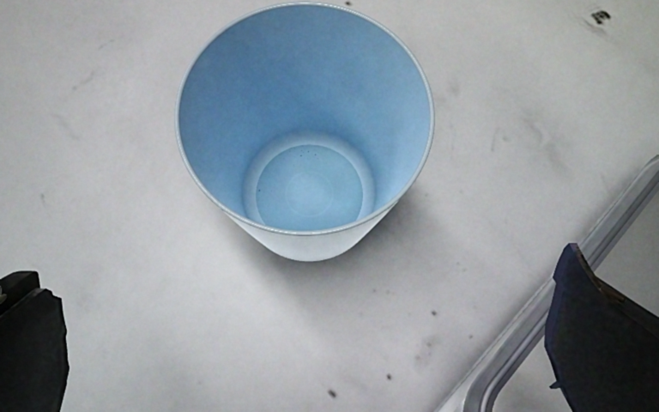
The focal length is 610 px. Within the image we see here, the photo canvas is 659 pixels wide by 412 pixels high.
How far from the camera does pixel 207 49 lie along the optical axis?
0.608 ft

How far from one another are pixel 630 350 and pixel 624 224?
0.430 feet

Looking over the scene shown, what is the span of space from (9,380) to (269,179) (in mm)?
156

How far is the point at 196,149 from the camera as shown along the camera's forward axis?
19.2cm

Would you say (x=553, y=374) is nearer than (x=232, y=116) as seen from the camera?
Yes

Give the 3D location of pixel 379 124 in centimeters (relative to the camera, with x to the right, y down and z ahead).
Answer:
(1.8, -3.0, 22.6)

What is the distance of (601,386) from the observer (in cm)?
10.5

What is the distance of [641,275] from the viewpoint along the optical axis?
210mm

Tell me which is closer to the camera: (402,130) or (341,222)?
(402,130)

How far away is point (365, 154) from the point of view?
0.822ft

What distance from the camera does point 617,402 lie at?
0.100m

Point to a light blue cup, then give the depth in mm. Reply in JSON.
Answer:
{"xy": [323, 153], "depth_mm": 258}

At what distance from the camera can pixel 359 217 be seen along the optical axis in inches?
9.84

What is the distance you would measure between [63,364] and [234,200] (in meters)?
0.111

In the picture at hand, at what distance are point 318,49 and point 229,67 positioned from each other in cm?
3.1

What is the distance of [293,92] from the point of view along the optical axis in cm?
23.1

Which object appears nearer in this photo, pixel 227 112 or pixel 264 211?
pixel 227 112

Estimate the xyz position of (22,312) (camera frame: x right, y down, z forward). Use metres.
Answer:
(-0.056, 0.019, 0.111)
